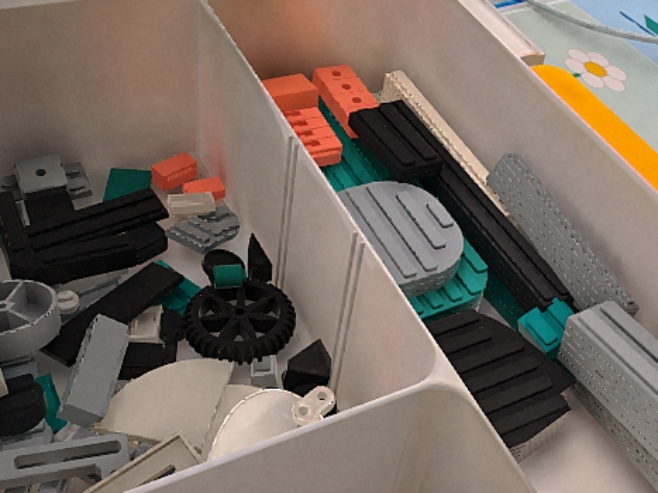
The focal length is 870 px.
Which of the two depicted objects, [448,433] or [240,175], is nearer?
[448,433]

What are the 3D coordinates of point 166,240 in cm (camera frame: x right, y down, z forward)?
(-5.9, -0.3, 32.8)

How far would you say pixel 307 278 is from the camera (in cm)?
28.7

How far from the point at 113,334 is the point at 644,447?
6.67 inches

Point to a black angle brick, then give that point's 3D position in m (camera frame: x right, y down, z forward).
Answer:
(16,255), at (-0.102, 0.003, 0.296)

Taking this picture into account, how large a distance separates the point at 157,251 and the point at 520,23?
0.261 meters

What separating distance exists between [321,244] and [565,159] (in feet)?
0.315

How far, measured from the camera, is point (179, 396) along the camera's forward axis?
10.91 inches

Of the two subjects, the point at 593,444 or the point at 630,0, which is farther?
the point at 630,0

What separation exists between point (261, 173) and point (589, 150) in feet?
0.371

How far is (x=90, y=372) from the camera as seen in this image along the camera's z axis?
0.873 feet

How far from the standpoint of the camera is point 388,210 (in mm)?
310

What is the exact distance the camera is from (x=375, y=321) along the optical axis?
0.246 meters

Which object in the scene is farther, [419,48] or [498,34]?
[419,48]

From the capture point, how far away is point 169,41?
33.6cm

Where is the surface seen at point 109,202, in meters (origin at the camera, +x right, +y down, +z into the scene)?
(-0.080, -0.017, 0.327)

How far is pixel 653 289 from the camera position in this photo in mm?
276

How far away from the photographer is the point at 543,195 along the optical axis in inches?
12.17
